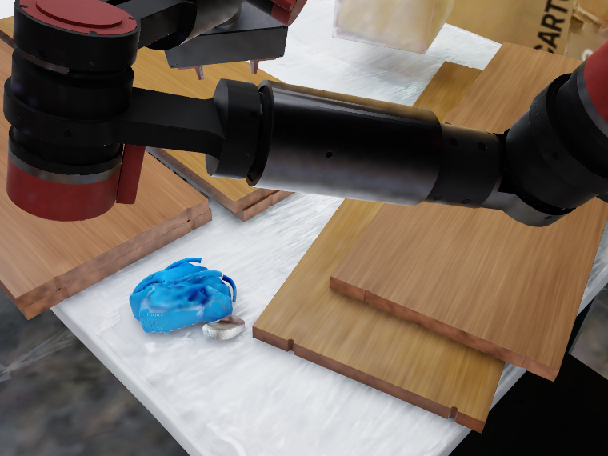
Q1. Find the distance between the large brown wooden panel at column 301, row 306 and the camera. [centimetres] Tell me briefly.
A1. Somewhere near 90.3cm.

Q2. I'd like the distance from the camera to the wooden board at column 158, row 241. [centimetres] Tell me briefly.
A2. About 100.5cm.

Q3. Please report the distance between the lens and point column 505, row 76. [centimetres] Tell me briefly.
A3. Maybe 136.5cm.

Q4. Point column 504, row 54 vs point column 427, row 350: how much deeper into the scene is the first, in centimetres? Tell me briefly.
A4. It's 58.8cm deeper.

Q5. Please report the distance between the lens and point column 606, row 157. [centimetres] Tell me briefly.
A5. I'd say 39.5cm.

Q6. At what distance from the camera does point column 14, row 266 appear, in centimetres? Tell me briefly.
A6. Around 91.0cm.

